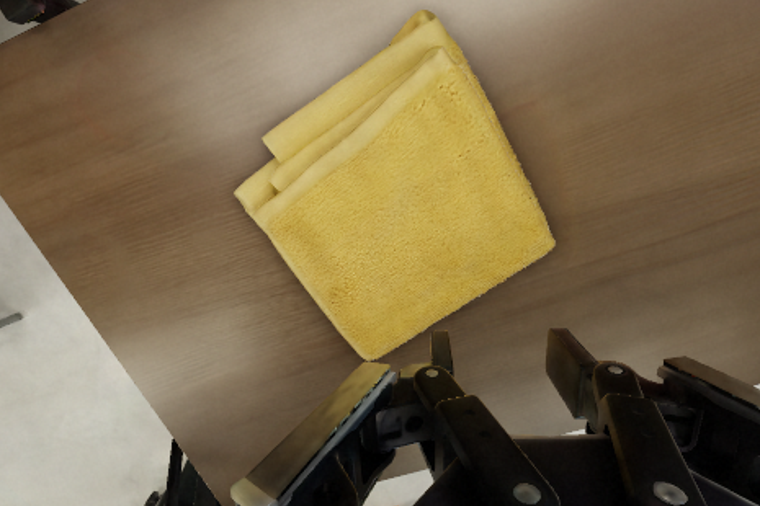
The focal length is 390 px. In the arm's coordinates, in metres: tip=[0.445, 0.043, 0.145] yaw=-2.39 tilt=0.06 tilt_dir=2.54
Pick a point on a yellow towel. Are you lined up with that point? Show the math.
Yellow towel: pixel (412, 147)
Going straight down, the gripper lands at: (464, 267)
Offset right in the picture ≈ -0.037 m
Offset up in the picture ≈ 0.085 m
Picture right, in the arm's axes = (cos(yaw), sin(yaw)) = (cos(-2.39), sin(-2.39)) = (-0.731, -0.683)
Picture up, in the arm's axes = (-sin(yaw), cos(yaw)) = (0.683, -0.731)
Move = offset right · picture right + offset up · picture up = -0.037 · (-0.731, -0.683) + 0.085 · (0.683, -0.731) = (0.085, -0.037) m
New position = tip + move = (0.445, 0.043) + (0.085, -0.037) = (0.530, 0.006) m
Distance to move = √(0.085² + (-0.037)²) = 0.093 m
Lined up (within 0.02 m)? 0.093 ≥ 0.02, so no
